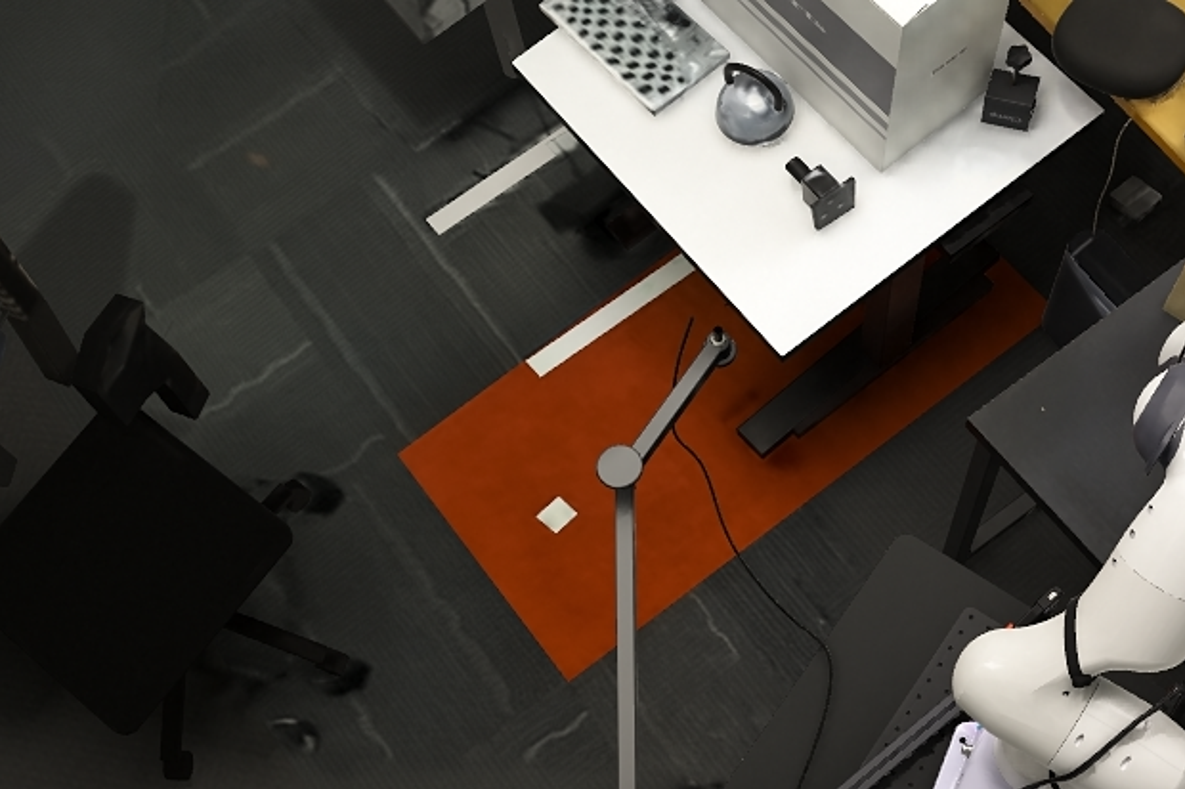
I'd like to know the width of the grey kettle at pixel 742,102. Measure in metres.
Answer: 0.13 metres
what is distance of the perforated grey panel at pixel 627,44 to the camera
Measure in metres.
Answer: 2.74 metres
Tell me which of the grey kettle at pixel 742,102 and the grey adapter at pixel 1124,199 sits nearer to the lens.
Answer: The grey kettle
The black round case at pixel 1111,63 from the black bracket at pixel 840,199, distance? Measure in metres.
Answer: 0.45 metres
